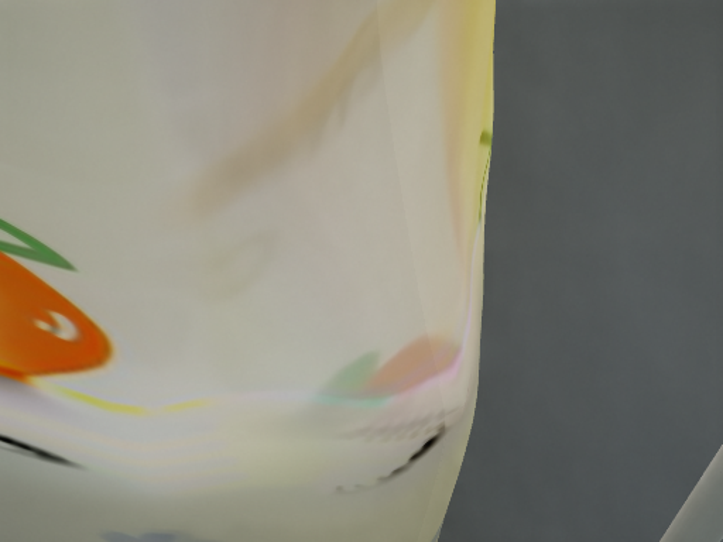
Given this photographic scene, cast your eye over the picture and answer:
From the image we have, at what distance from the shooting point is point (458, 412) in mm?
1011

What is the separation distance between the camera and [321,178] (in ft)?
2.529

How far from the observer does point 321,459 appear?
985 mm

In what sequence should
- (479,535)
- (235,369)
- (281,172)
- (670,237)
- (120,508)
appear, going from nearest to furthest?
(281,172) < (235,369) < (120,508) < (479,535) < (670,237)

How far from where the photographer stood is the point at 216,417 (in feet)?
3.033

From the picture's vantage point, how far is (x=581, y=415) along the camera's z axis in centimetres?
180.0

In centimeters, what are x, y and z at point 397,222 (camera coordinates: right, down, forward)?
(1.6, -2.2, 85.6)

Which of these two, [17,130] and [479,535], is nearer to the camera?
[17,130]

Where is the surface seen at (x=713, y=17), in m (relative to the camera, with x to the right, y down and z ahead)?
(0.374, -0.269, 1.998)

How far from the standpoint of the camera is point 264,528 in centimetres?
108.2

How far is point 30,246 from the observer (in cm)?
76.5

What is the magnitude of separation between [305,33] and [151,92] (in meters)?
0.063

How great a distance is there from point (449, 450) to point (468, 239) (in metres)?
0.142

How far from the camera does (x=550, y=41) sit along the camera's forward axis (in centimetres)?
197.6

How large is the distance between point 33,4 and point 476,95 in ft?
1.094

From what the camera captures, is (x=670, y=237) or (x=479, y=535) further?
(x=670, y=237)

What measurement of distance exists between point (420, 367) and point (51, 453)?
20.7 cm

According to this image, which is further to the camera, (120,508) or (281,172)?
(120,508)

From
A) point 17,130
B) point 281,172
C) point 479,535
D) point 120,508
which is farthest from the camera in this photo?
point 479,535

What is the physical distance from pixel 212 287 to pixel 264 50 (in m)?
0.156

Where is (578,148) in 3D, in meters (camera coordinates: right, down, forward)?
(0.222, -0.125, 1.923)

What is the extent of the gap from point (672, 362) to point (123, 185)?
120.0 cm

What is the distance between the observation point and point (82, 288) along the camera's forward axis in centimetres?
78.6
